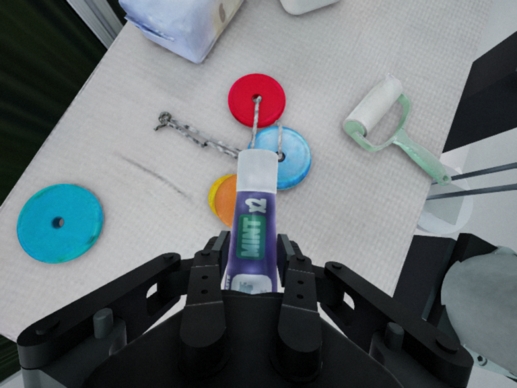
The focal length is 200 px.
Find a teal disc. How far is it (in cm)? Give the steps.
Position in the image: (37, 242)
Opposite edges: (60, 184), (60, 263)
Size in pixels = 263 - 184 = 79 px
True size ≈ 11.8 cm
Depth = focal length * true size / size in pixels = 200 * 11.8 / 79 = 29.9 cm
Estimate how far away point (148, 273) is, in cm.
8.9
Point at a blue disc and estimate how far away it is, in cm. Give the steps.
Position in the image: (299, 164)
Opposite edges: (291, 187), (297, 132)
Size in pixels = sqrt((297 - 291)^2 + (187 - 132)^2) = 55 px
True size ≈ 9.3 cm
Depth = focal length * true size / size in pixels = 200 * 9.3 / 55 = 33.8 cm
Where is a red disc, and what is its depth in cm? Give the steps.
Position in the image: (271, 113)
Opposite edges: (228, 100), (286, 100)
Size in pixels = 286 - 228 = 58 px
True size ≈ 9.7 cm
Depth = focal length * true size / size in pixels = 200 * 9.7 / 58 = 33.4 cm
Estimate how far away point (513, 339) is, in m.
0.23
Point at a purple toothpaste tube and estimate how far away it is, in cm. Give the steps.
Position in the image: (248, 234)
Opposite edges: (230, 241), (276, 243)
Size in pixels = sqrt((276 - 230)^2 + (243 - 241)^2) = 46 px
True size ≈ 3.4 cm
Depth = focal length * true size / size in pixels = 200 * 3.4 / 46 = 14.8 cm
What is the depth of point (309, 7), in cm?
36.0
